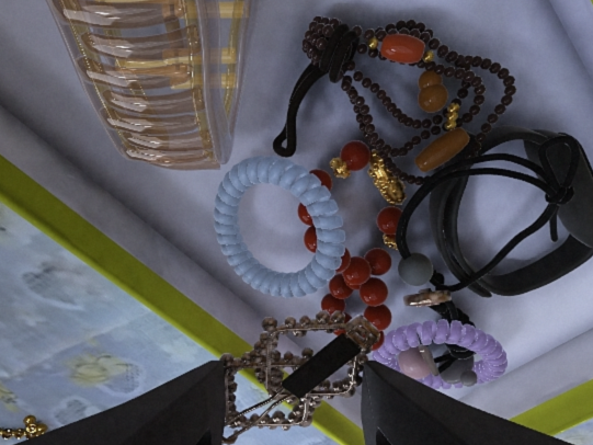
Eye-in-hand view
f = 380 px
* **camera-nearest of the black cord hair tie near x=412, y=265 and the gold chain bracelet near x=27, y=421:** The black cord hair tie
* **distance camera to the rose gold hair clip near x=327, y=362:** 8 centimeters
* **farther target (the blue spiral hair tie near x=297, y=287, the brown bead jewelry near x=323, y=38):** The blue spiral hair tie
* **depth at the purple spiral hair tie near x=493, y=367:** 16 centimeters
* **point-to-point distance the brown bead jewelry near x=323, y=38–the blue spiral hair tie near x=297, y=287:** 8 centimeters
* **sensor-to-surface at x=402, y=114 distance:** 12 centimeters
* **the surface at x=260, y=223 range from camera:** 15 centimeters
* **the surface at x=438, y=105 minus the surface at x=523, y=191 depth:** -3 centimeters
